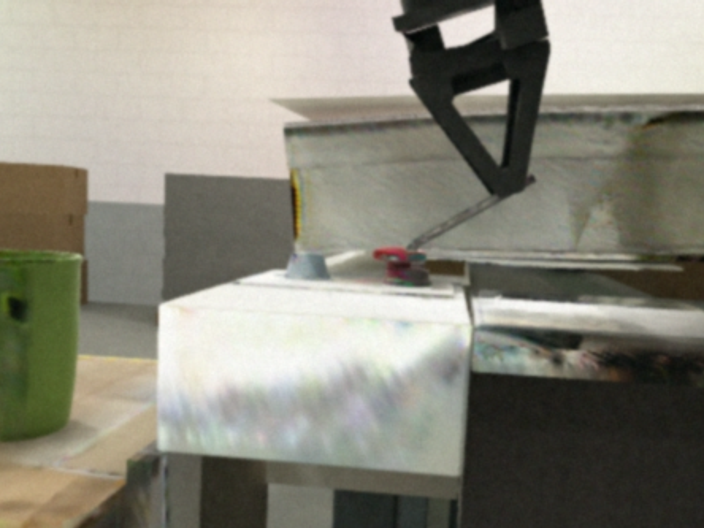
1. Could you check which is nearer to the camera, the grey knob or the hex key? Answer in a sentence.
Of the two, the grey knob and the hex key, the one nearest the camera is the hex key.
2. Please work out how wide the control box seen at <238, 362> is. Answer in a sentence.
The breadth of the control box seen at <238, 362> is about 15 cm.
3. Can you see whether the control box seen at <238, 362> or the red push button seen at <392, 252> is farther from the camera? Answer in a sentence.
Of the control box seen at <238, 362> and the red push button seen at <392, 252>, the one farther from the camera is the red push button.
4. How long would a straight line from the control box seen at <238, 362> to the grey knob seen at <306, 271> be? Answer in a sentence.
Measured in 3D, the distance from the control box seen at <238, 362> to the grey knob seen at <306, 271> is 14 cm.
